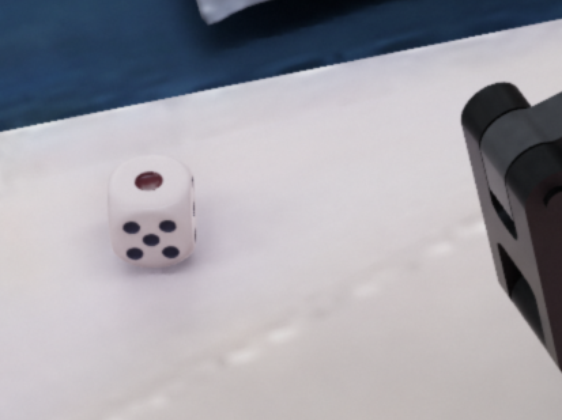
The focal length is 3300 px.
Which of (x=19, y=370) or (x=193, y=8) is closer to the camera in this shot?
(x=19, y=370)

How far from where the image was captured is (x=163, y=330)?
0.695m

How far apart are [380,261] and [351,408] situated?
0.140 ft

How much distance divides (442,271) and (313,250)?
0.095 feet

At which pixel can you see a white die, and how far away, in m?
(165, 224), 0.699 m

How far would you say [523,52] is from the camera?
0.754 metres

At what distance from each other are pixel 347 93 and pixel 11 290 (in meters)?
0.094

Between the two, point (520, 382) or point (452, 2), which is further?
point (452, 2)

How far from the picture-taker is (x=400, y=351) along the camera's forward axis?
0.686m

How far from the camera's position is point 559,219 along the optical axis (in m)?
0.578

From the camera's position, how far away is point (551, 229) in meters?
0.579

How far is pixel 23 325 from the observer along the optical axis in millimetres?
700

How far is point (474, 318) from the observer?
0.691 metres

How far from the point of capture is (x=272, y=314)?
2.283 ft

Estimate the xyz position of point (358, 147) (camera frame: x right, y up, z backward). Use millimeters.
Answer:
(17, 14, -733)

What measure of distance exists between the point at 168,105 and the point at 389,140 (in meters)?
0.053

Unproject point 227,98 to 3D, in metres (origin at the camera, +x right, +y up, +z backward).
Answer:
(-0.012, 0.025, -0.750)
